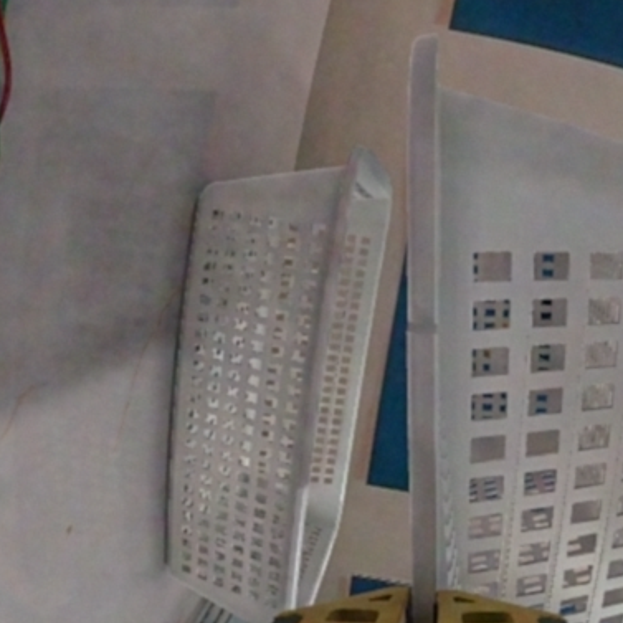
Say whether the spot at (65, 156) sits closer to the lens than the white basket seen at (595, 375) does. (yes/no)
No
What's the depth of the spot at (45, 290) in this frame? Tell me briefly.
248 millimeters or so.
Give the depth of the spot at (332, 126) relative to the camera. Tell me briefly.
Depth: 664 millimeters.
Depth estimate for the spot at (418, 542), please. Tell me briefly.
122 millimeters or so.
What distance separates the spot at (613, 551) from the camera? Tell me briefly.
It's roughly 141 millimeters from the lens.
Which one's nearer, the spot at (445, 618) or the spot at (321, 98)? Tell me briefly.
It looks like the spot at (445, 618) is nearer.
